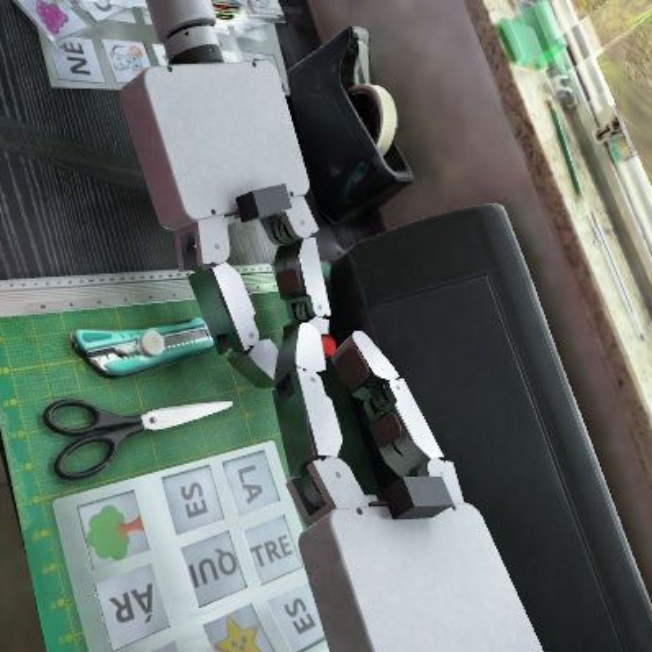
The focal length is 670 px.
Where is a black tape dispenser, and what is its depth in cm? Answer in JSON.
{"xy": [357, 192], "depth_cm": 73.6}
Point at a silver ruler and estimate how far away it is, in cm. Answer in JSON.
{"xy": [0, 300], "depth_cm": 52.8}
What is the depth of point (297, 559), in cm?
60.2
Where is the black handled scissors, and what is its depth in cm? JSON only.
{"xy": [100, 418], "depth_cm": 53.7}
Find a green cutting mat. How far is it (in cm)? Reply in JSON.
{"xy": [33, 356], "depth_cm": 53.1}
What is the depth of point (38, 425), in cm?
51.7
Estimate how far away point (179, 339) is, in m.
0.60
